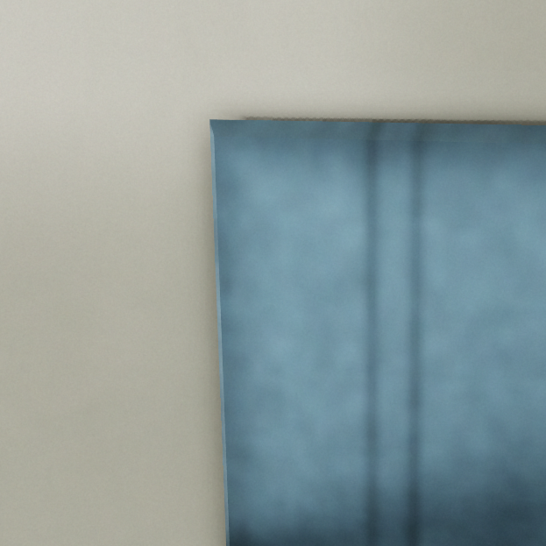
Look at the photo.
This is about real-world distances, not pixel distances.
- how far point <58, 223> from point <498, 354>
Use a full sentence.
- Point <58, 223> and point <498, 354> are 44 millimetres apart.
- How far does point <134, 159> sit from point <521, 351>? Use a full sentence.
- As the crow flies, point <521, 351> to point <134, 159> is 40 millimetres.
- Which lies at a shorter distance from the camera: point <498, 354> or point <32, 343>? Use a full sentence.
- Out of point <498, 354> and point <32, 343>, closest to the camera is point <498, 354>.
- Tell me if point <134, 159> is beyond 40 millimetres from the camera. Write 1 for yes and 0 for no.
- 1
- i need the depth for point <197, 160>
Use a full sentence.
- The depth of point <197, 160> is 98 millimetres.
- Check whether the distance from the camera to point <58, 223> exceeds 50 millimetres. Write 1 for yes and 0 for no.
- 1
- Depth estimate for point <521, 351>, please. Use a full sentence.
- From the viewpoint of this photo, point <521, 351> is 87 millimetres away.
